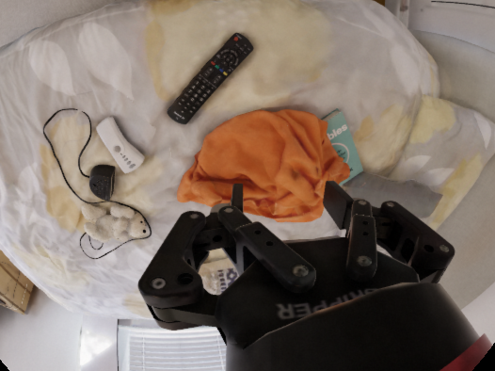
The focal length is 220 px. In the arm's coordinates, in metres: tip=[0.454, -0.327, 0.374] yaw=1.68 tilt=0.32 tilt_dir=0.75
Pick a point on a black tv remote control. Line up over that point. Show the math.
Black tv remote control: pixel (240, 51)
Going straight down, the gripper lands at: (228, 94)
Gap right in the picture ≈ 0.024 m
Gap up in the picture ≈ 0.087 m
Picture right, in the arm's axes = (cos(yaw), sin(yaw)) = (cos(1.68), sin(1.68)) = (-0.109, 0.994)
Picture up, in the arm's axes = (-sin(yaw), cos(yaw)) = (-0.994, -0.109)
Move = gap right · picture right + gap up · picture up = 0.024 · (-0.109, 0.994) + 0.087 · (-0.994, -0.109) = (-0.089, 0.014) m
Goal = tip + move = (0.454, -0.327) + (-0.089, 0.014) = (0.365, -0.313) m
Distance to move = √((-0.089)² + 0.014²) = 0.090 m
Lined up to begin with (within 0.02 m)? 0.090 ≥ 0.02, so no
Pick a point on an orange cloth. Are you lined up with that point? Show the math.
Orange cloth: pixel (251, 144)
Going straight down, the gripper lands at: (228, 94)
Gap right in the picture ≈ 0.032 m
Gap up in the picture ≈ -0.085 m
Picture right, in the arm's axes = (cos(yaw), sin(yaw)) = (cos(1.68), sin(1.68)) = (-0.109, 0.994)
Picture up, in the arm's axes = (-sin(yaw), cos(yaw)) = (-0.994, -0.109)
Move = gap right · picture right + gap up · picture up = 0.032 · (-0.109, 0.994) + (-0.085) · (-0.994, -0.109) = (0.081, 0.041) m
Goal = tip + move = (0.454, -0.327) + (0.081, 0.041) = (0.535, -0.286) m
Distance to move = √(0.081² + 0.041²) = 0.091 m
Lined up (within 0.02 m)? 0.091 ≥ 0.02, so no
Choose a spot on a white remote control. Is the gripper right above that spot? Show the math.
White remote control: pixel (130, 159)
Going straight down, the gripper lands at: (228, 94)
Gap right in the picture ≈ -0.227 m
Gap up in the picture ≈ -0.114 m
Picture right, in the arm's axes = (cos(yaw), sin(yaw)) = (cos(1.68), sin(1.68)) = (-0.109, 0.994)
Picture up, in the arm's axes = (-sin(yaw), cos(yaw)) = (-0.994, -0.109)
Move = gap right · picture right + gap up · picture up = -0.227 · (-0.109, 0.994) + (-0.114) · (-0.994, -0.109) = (0.138, -0.213) m
Goal = tip + move = (0.454, -0.327) + (0.138, -0.213) = (0.592, -0.540) m
Distance to move = √(0.138² + (-0.213)²) = 0.254 m
Lined up (within 0.02 m)? 0.254 ≥ 0.02, so no
